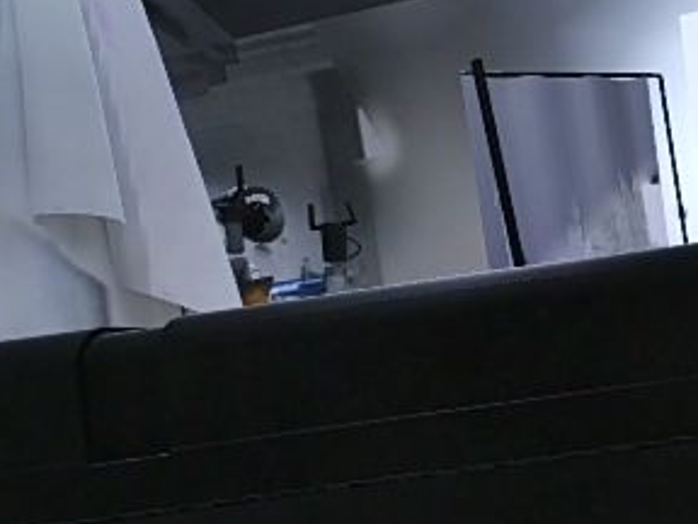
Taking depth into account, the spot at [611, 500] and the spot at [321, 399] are 4.5 centimeters apart.
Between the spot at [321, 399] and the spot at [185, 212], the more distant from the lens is the spot at [185, 212].
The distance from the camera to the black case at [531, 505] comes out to 7.6 centimeters.
